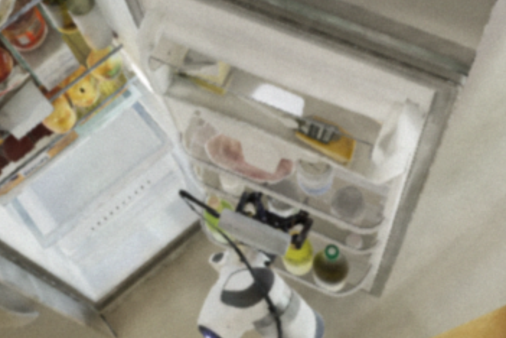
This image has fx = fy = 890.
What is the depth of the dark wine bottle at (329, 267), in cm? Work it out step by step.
Physical span ≈ 7.4 cm
Opposite edges: (313, 267), (348, 267)
Span in pixels = 348 - 313 = 35 px
Distance = focal length * physical span / span in pixels = 890 * 7.4 / 35 = 188.2 cm
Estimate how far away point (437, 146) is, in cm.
124.7
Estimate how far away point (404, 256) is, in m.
2.650
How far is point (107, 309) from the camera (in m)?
2.659
